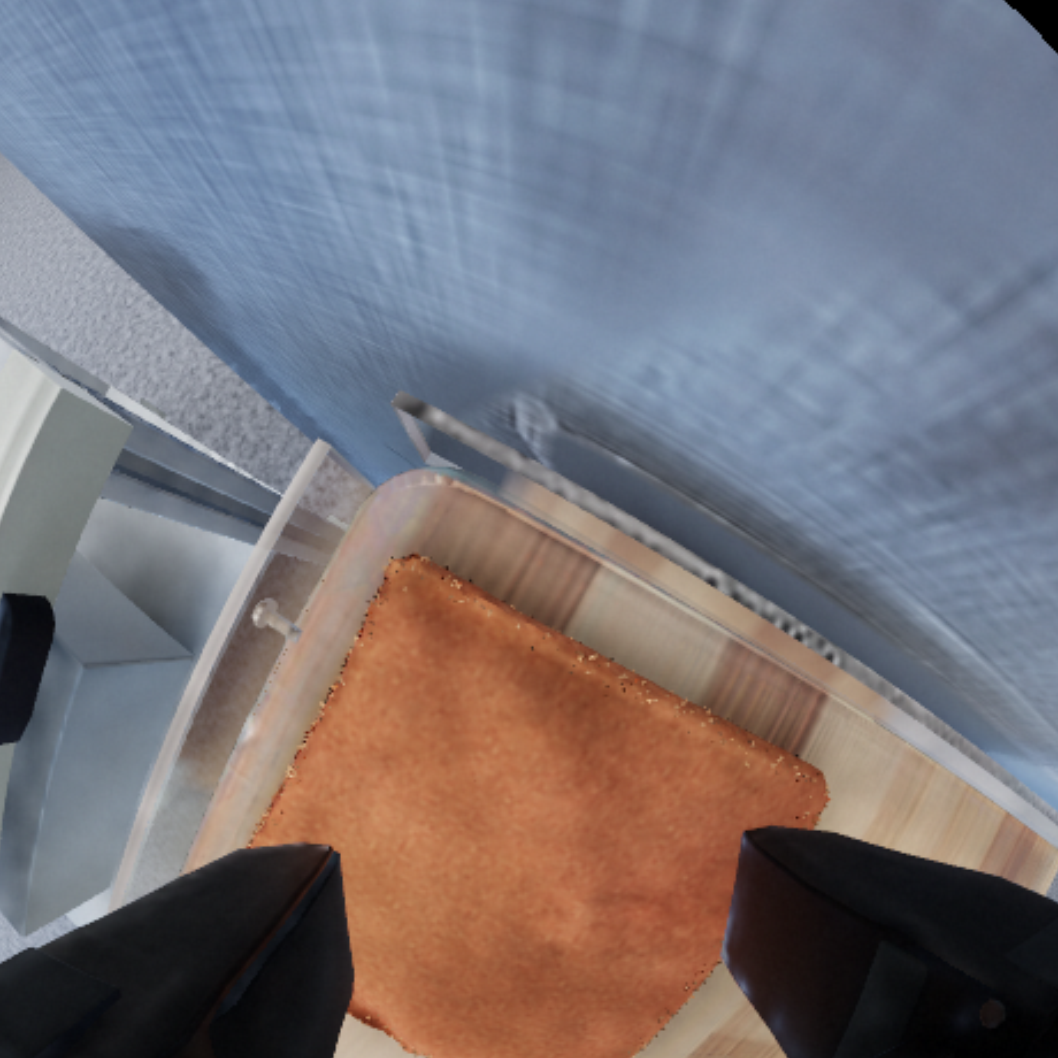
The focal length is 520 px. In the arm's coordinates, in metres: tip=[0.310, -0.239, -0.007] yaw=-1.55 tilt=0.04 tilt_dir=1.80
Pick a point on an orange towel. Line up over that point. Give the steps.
Orange towel: pixel (599, 819)
Where the gripper would land: (539, 832)
Offset right in the picture ≈ 0.011 m
Offset up in the picture ≈ 0.002 m
Picture right, in the arm's axes = (cos(yaw), sin(yaw)) = (cos(-1.55), sin(-1.55)) = (0.021, -1.000)
Picture up, in the arm's axes = (-sin(yaw), cos(yaw)) = (1.000, 0.021)
Move = offset right × picture right + offset up × picture up = 0.011 × (0.021, -1.000) + 0.002 × (1.000, 0.021) = (0.002, -0.011) m
Goal = tip + move = (0.310, -0.239) + (0.002, -0.011) = (0.312, -0.250) m
Distance to move = √(0.002² + (-0.011)²) = 0.011 m
Lined up before moving (within 0.02 m)? 0.011 < 0.02, so yes
